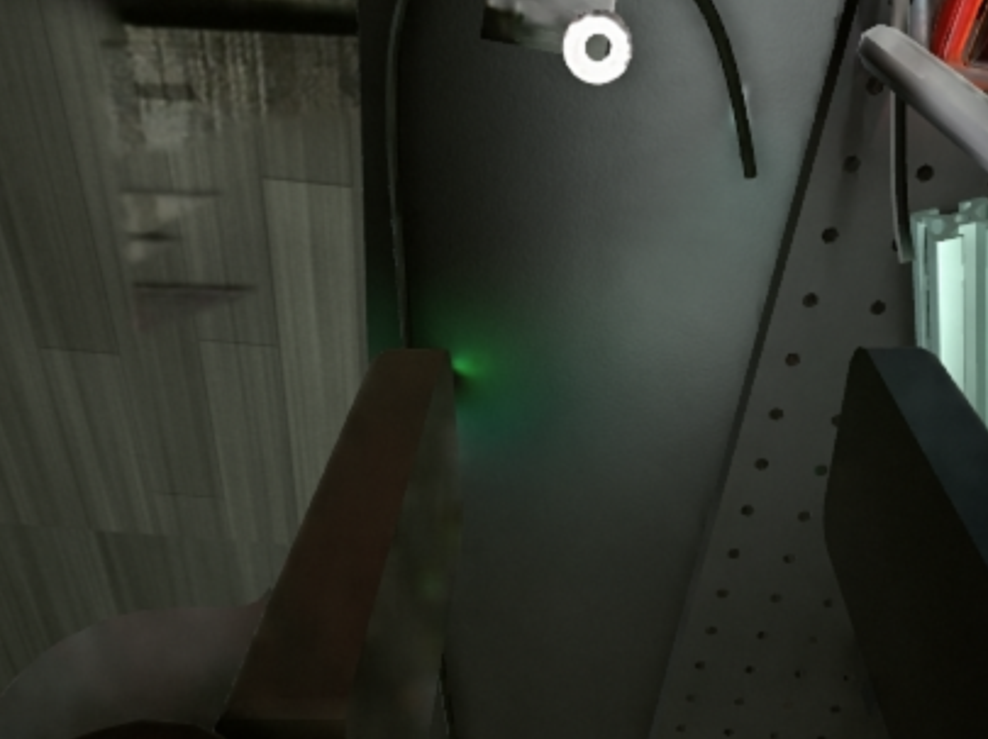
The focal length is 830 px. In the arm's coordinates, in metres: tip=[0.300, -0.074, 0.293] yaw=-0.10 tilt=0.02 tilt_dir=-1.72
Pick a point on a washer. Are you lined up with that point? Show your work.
Washer: pixel (606, 67)
Spot straight below the gripper: (603, 24)
Error right in the picture ≈ 0.001 m
Error up in the picture ≈ -0.013 m
Picture right, in the arm's axes = (cos(yaw), sin(yaw)) = (cos(-0.10), sin(-0.10)) = (0.995, -0.100)
Picture up, in the arm's axes = (-sin(yaw), cos(yaw)) = (0.100, 0.995)
Move = error right * picture right + error up * picture up = 0.001 * (0.995, -0.100) + (-0.013) * (0.100, 0.995) = (0.000, -0.013) m
Target = tip + move = (0.300, -0.074) + (0.000, -0.013) = (0.300, -0.087) m
Distance to move = sqrt(0.000^2 + (-0.013)^2) = 0.013 m
Lined up (within 0.02 m)? 0.013 < 0.02, so yes
